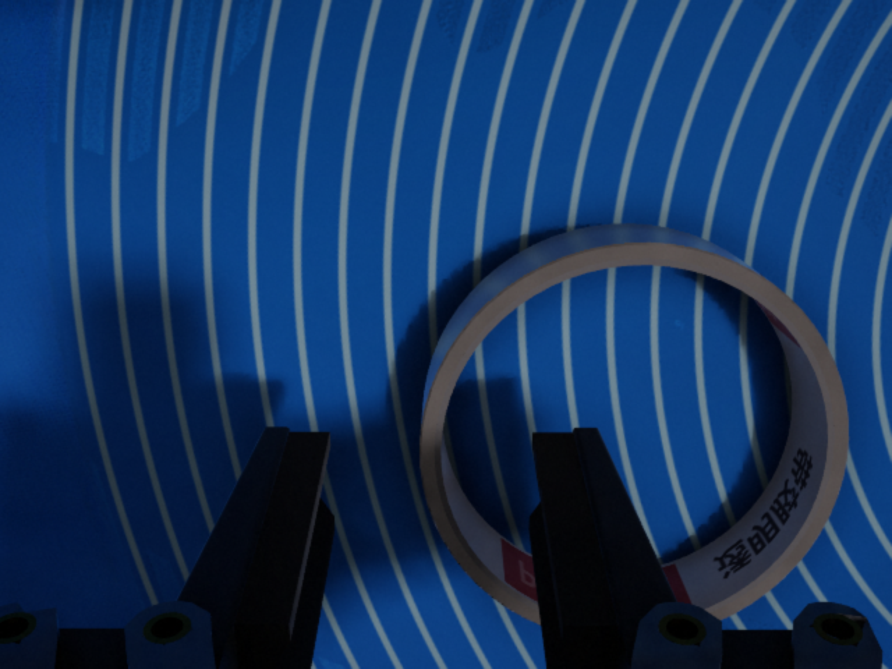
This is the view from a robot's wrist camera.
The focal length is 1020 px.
What translation of the gripper, in its own frame, lands the fingertips on the spot at (733, 562)?
A) left by 6 centimeters, down by 3 centimeters, forward by 2 centimeters B) right by 6 centimeters, up by 3 centimeters, forward by 2 centimeters C) left by 6 centimeters, up by 3 centimeters, forward by 2 centimeters D) right by 6 centimeters, down by 3 centimeters, forward by 2 centimeters
D)
left/right + up/down from the tool axis to the spot at (802, 552)
A) left by 8 centimeters, up by 2 centimeters B) left by 8 centimeters, down by 2 centimeters C) right by 8 centimeters, down by 2 centimeters D) right by 8 centimeters, up by 2 centimeters
C)
Which is closest to the gripper fingers — the spot at (474, 328) or the tape roll at (811, 463)?
A) the tape roll at (811, 463) B) the spot at (474, 328)
B)
